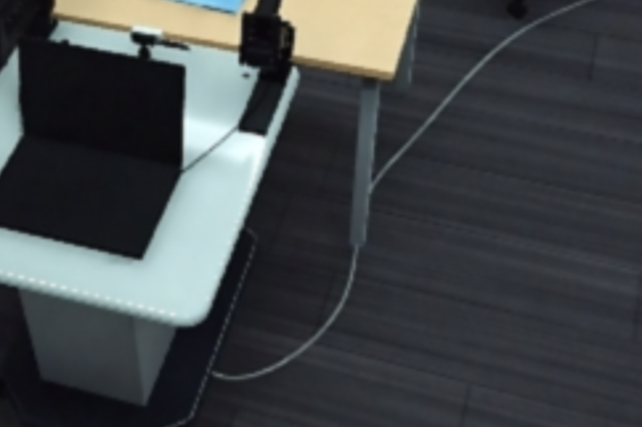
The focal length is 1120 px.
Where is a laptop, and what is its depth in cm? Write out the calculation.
Position in the image: (120, 133)
Endpoints: (66, 243), (111, 51)
Apparent size = √((111 - 66)² + (243 - 51)²) = 197 px
Real size ≈ 41.0 cm
Distance = focal length · real size / apparent size = 1120 · 41.0 / 197 = 233.1 cm
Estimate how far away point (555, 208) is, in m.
3.273
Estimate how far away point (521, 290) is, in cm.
307.2
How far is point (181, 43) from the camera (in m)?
2.767
